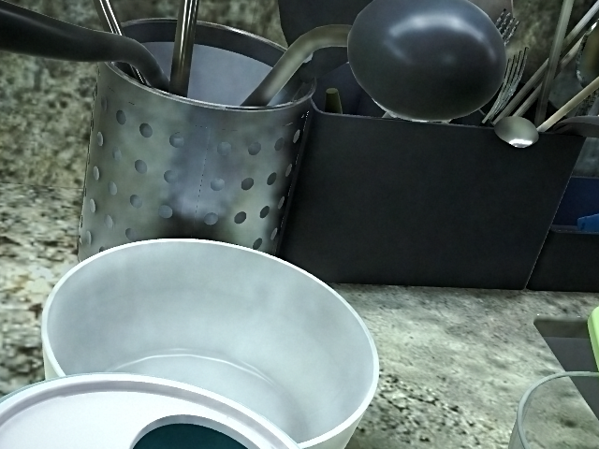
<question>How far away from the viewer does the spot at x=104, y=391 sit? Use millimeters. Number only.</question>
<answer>228</answer>
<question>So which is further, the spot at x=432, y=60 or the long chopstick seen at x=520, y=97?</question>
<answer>long chopstick seen at x=520, y=97</answer>
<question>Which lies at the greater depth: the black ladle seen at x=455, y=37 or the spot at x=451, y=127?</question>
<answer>spot at x=451, y=127</answer>
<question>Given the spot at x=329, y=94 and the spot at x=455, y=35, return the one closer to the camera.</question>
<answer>spot at x=455, y=35</answer>
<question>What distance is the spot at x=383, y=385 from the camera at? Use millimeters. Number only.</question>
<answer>520</answer>
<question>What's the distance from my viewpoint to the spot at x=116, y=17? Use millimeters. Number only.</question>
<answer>504</answer>
